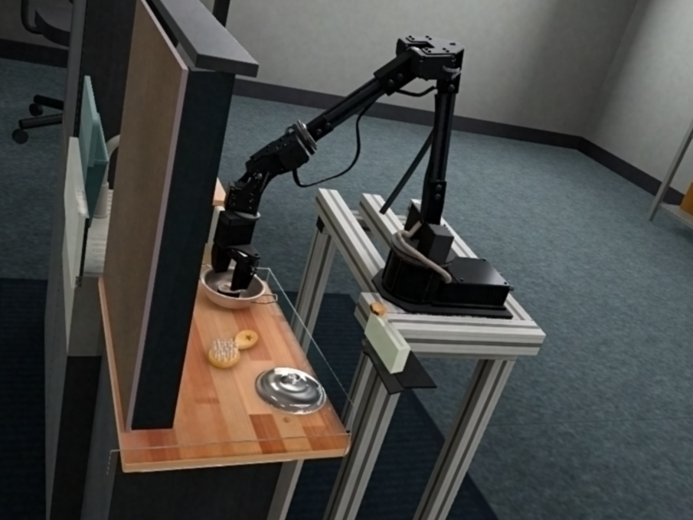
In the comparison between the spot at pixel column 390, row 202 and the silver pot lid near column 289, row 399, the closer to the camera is the silver pot lid near column 289, row 399.
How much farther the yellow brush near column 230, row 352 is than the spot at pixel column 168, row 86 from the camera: 24.8 centimetres.
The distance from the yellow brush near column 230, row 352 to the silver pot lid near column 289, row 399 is 9.8 centimetres.
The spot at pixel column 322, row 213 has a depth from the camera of 139.4 centimetres.
